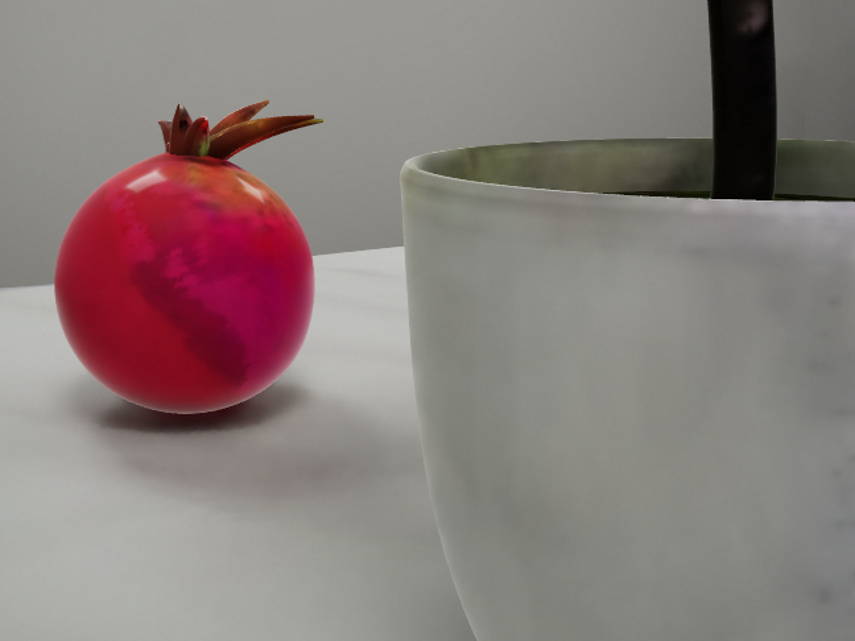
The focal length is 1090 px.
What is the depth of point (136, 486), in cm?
26.0
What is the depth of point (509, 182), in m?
0.194
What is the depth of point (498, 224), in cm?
13.0
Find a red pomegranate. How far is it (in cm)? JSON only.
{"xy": [162, 286], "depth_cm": 27.8}
